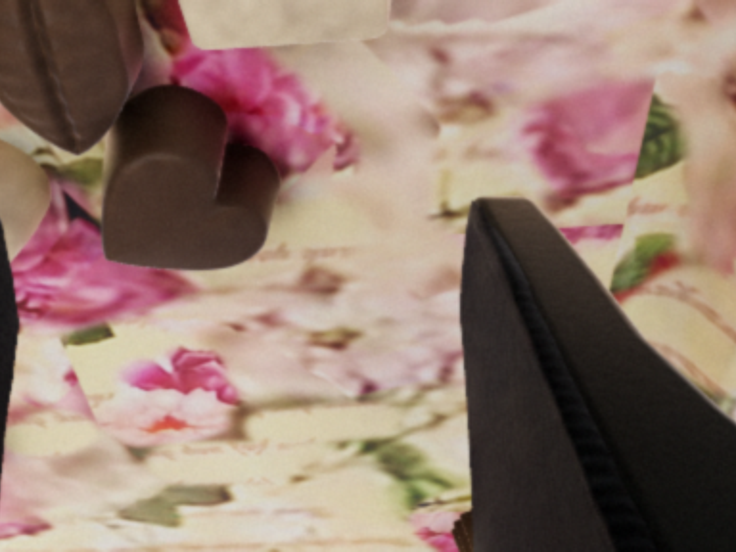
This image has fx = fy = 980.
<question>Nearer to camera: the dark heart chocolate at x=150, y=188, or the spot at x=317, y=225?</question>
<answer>dark heart chocolate at x=150, y=188</answer>
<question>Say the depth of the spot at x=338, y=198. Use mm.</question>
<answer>155</answer>
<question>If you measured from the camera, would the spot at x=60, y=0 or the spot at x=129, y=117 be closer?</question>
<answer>spot at x=60, y=0</answer>
